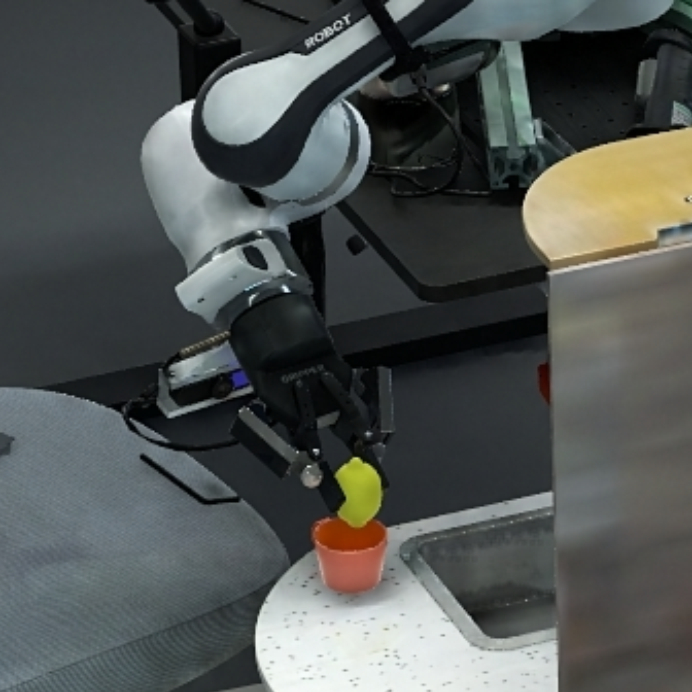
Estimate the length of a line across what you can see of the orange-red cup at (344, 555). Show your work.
Real size ≈ 5.2 cm
Edge pixels: (317, 555), (384, 555)
Size in pixels = 384 − 317 = 67 px
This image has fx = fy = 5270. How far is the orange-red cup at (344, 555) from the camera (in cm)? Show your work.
Depth = focal length × real size / size in pixels = 5270 × 5.2 / 67 = 409.0 cm
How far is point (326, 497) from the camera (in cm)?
408.7
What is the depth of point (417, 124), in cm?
441.2
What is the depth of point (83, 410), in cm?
459.1
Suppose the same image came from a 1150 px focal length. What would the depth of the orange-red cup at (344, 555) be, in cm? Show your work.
Depth = focal length × real size / size in pixels = 1150 × 5.2 / 67 = 89.3 cm
